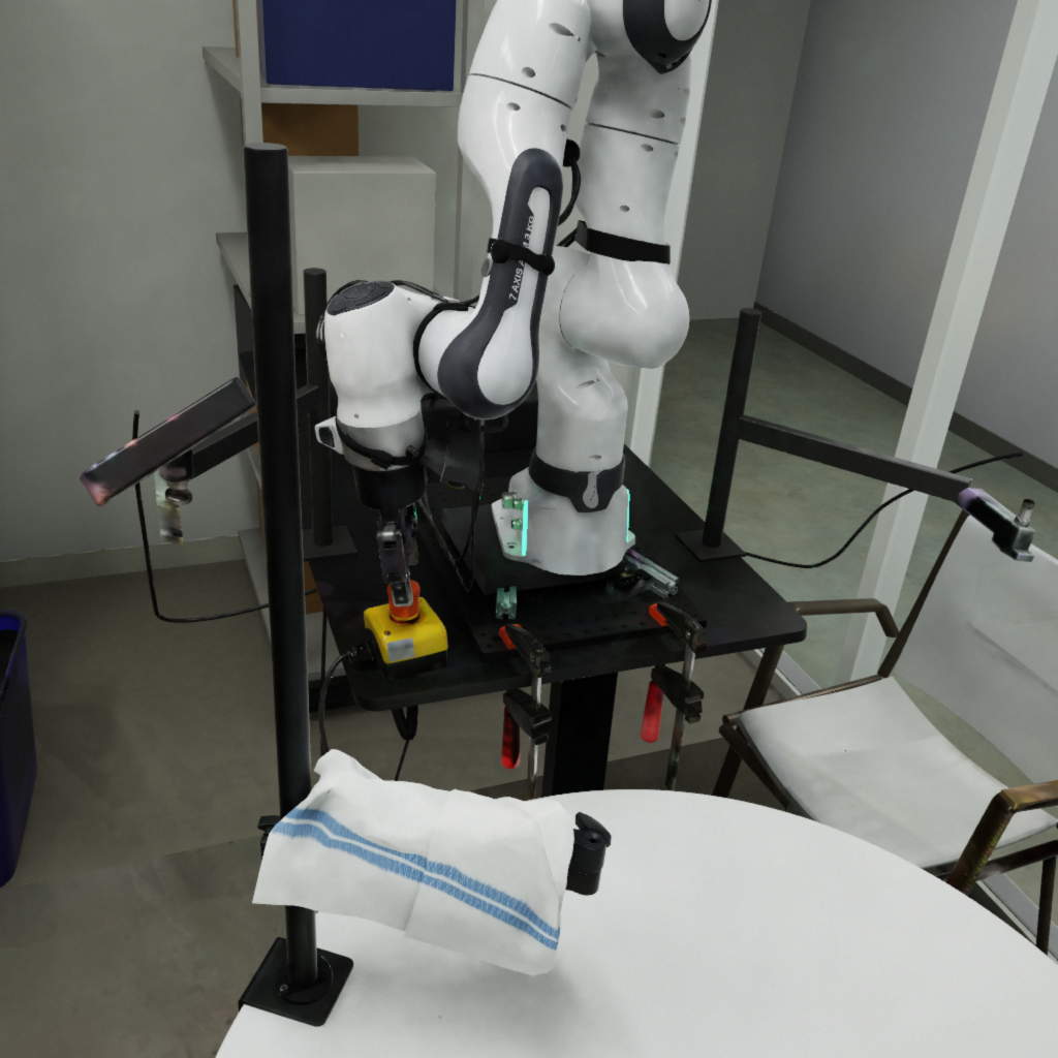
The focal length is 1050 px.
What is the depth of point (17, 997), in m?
1.755
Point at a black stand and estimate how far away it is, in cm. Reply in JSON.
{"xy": [276, 365], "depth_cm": 70.5}
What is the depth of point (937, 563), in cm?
194.6
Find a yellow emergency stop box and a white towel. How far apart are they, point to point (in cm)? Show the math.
Yellow emergency stop box: at (411, 644), depth: about 120.0 cm
White towel: at (453, 870), depth: about 85.4 cm
Difference in the image plane: about 16.3 cm
Depth difference = 120.0 - 85.4 = 34.6 cm
Distance = sqrt(difference in the image plane^2 + depth difference^2) = sqrt(16.3^2 + 34.6^2) = 38.2 cm
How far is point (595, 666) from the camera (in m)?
1.267
